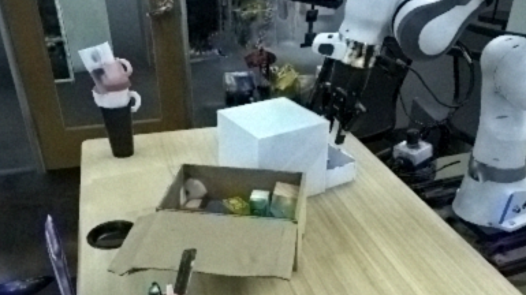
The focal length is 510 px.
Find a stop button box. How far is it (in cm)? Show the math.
Pixel: (405, 153)
Opposite edges: (400, 142), (424, 166)
Size in the image = √((424 - 400)² + (166 - 142)²) = 34 px
Real size ≈ 9.2 cm
Depth = focal length · real size / size in the image = 510 · 9.2 / 34 = 138.0 cm
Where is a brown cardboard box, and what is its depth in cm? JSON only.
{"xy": [263, 243], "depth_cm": 75.4}
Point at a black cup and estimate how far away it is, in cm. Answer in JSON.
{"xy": [118, 142], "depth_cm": 119.0}
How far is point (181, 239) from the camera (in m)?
0.765
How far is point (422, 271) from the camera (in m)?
0.870
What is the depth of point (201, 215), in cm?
81.3
